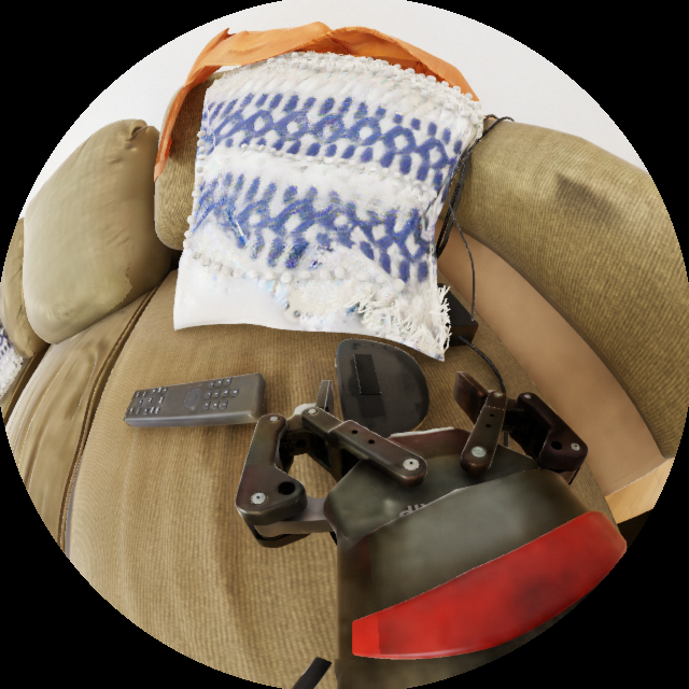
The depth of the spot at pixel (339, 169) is 20.3 cm.
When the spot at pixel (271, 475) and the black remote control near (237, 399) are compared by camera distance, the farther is the black remote control near (237, 399).
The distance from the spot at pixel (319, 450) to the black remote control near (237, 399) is 10.2 cm.
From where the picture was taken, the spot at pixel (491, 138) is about 18.8 cm away.
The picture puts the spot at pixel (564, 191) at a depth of 11.4 cm.
